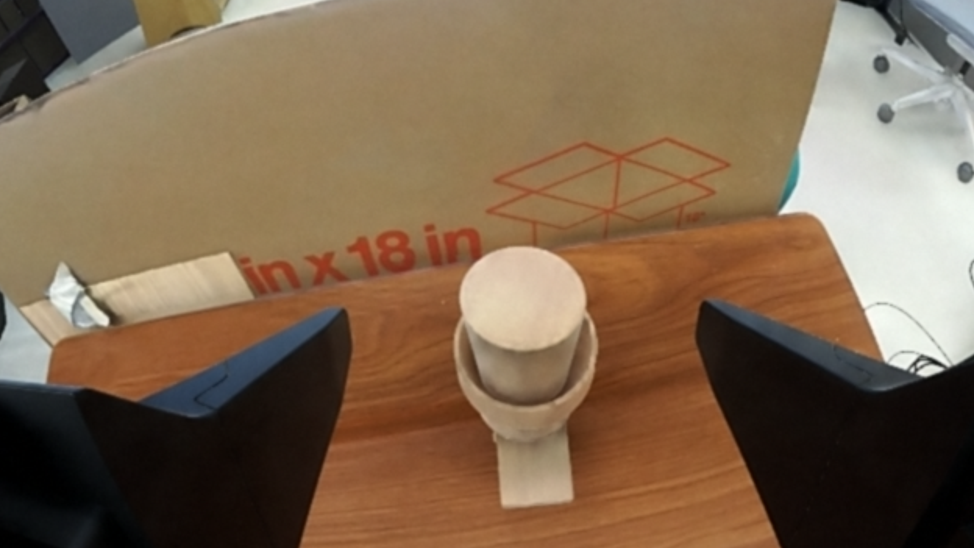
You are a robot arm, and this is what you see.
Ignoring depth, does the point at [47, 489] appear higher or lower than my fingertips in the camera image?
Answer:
lower
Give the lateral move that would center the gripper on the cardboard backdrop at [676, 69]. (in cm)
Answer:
right: 9.4 centimetres
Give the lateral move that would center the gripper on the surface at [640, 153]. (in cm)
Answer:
right: 8.3 centimetres
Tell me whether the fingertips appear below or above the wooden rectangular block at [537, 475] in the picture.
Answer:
above
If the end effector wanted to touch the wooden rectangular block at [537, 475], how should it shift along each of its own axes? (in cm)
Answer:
right: 1.0 centimetres; down: 9.6 centimetres; forward: 5.3 centimetres
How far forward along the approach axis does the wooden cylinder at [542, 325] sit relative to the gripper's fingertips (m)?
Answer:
approximately 0.010 metres
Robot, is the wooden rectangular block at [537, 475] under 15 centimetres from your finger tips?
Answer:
yep
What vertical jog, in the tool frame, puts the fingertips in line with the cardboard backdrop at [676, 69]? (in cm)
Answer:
up: 5.8 centimetres
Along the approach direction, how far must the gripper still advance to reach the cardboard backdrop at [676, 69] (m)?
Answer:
approximately 0.179 metres
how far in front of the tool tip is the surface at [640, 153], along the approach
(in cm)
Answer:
approximately 20.1 centimetres
